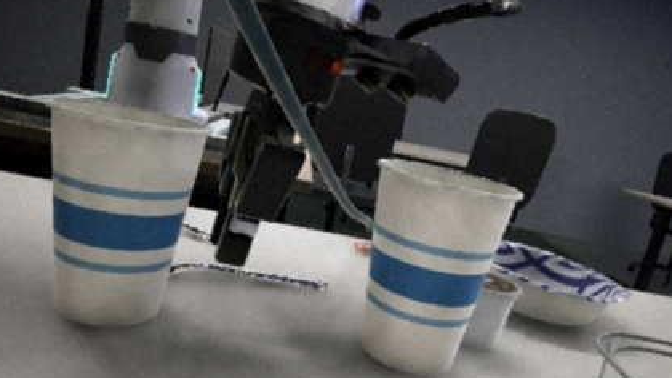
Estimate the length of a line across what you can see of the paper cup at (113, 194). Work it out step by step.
Real size ≈ 13.5 cm
Opposite edges: (88, 324), (131, 107)
Apparent size = √((131 − 88)² + (324 − 107)²) = 221 px
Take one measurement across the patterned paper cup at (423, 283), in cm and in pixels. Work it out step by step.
Real size ≈ 13.5 cm
Opposite edges: (402, 369), (452, 170)
Apparent size = √((452 − 402)² + (369 − 170)²) = 205 px
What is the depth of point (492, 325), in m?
0.386
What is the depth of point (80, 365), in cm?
27.1
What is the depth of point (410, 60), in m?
0.364
